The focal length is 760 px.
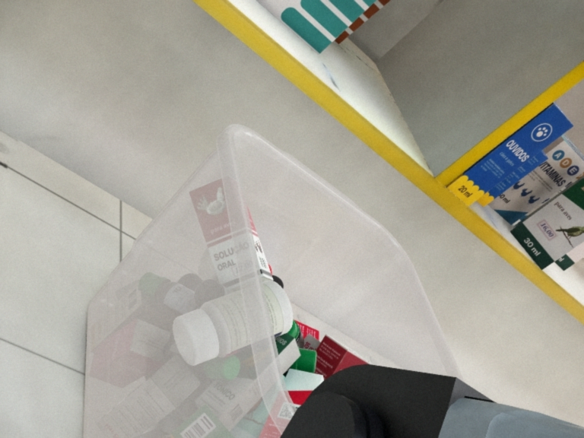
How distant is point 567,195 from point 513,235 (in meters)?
0.067

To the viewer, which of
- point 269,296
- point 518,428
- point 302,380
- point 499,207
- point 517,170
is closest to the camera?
point 518,428

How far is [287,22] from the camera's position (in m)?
0.614

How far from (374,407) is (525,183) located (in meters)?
0.572

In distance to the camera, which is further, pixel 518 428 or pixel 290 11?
pixel 290 11

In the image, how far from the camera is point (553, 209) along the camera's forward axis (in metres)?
0.760

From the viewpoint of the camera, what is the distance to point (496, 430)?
0.217m

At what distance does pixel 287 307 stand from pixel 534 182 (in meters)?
0.329

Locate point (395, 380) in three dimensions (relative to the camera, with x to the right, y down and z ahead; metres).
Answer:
(0.034, 0.054, 0.251)

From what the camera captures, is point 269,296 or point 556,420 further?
point 269,296

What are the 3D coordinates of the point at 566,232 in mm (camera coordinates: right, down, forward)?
(275, 13, 758)

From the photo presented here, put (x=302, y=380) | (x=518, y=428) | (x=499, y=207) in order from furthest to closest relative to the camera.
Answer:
(x=499, y=207) → (x=302, y=380) → (x=518, y=428)

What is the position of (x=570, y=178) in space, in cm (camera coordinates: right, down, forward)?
(28.8, -4.2, 78.1)

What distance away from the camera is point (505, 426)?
0.216 meters

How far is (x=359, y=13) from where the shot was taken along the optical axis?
24.37 inches

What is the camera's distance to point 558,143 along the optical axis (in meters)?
0.748

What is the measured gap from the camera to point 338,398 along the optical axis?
0.246 metres

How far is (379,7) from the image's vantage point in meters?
0.712

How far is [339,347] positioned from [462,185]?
0.607 feet

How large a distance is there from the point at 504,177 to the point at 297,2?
0.245 metres

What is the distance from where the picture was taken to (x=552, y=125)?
2.141 ft

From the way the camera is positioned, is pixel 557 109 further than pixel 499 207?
No

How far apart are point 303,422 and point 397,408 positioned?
32mm
